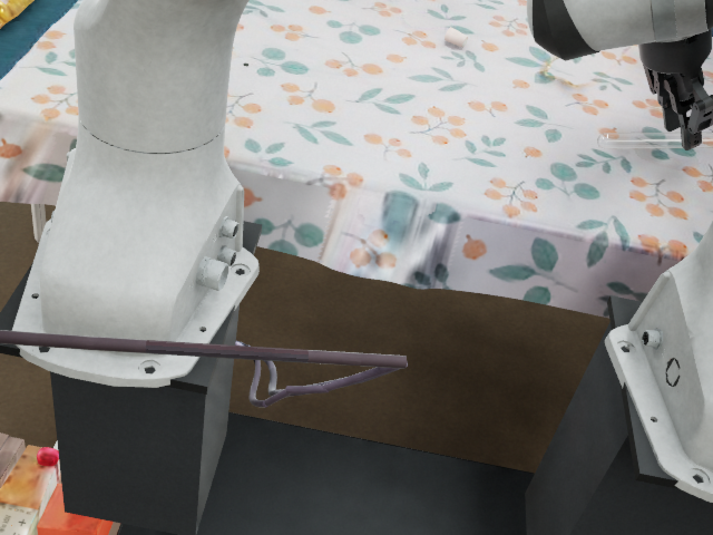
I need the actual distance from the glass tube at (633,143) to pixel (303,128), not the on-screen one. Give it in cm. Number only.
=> 38.9
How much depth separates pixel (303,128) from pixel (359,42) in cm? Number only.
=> 18.0
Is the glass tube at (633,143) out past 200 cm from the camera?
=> No.
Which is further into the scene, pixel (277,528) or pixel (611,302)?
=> pixel (277,528)
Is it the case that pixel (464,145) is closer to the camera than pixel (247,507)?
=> Yes.
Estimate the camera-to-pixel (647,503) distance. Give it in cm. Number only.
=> 77.8
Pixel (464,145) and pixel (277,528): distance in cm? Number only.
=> 58.5
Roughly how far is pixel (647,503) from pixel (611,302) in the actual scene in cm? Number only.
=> 18.4
